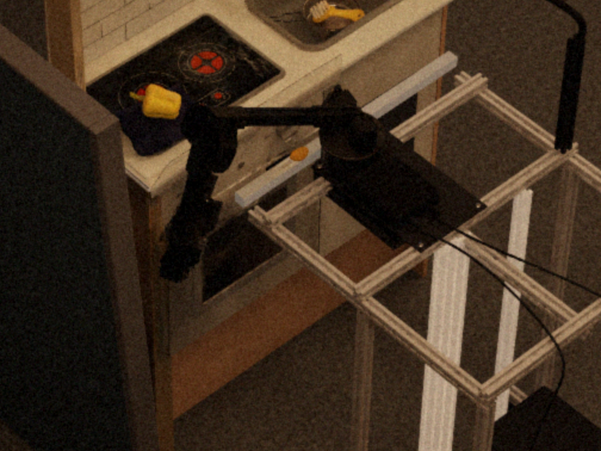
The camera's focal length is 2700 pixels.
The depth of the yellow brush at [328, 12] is 4.44 meters.
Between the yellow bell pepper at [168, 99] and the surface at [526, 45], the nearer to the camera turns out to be the yellow bell pepper at [168, 99].
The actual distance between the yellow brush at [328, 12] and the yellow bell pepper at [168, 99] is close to 0.41 meters.
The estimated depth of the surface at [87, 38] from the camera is 4.25 meters.
